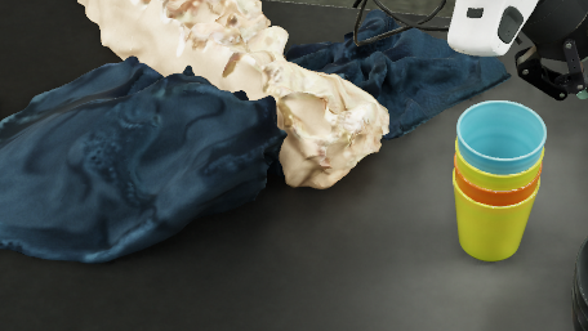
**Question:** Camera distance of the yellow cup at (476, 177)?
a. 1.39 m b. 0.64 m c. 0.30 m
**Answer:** a

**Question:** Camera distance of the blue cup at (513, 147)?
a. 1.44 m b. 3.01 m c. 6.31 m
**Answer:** a

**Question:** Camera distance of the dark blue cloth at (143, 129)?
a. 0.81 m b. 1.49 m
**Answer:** b

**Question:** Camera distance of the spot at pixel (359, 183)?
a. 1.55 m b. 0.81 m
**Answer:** a

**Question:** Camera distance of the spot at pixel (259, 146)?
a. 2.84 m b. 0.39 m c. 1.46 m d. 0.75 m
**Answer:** c

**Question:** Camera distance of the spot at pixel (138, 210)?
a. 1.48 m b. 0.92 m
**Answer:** a

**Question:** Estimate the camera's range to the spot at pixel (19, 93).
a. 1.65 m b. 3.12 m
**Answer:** a

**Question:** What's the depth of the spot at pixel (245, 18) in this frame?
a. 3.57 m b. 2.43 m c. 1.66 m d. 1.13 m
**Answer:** c

